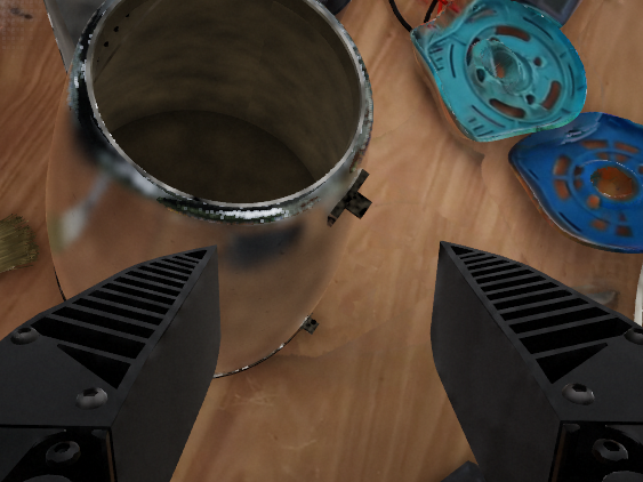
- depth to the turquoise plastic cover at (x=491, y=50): 18in
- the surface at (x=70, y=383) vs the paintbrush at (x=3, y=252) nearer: The surface at (x=70, y=383)
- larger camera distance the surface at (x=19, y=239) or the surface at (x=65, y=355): The surface at (x=19, y=239)
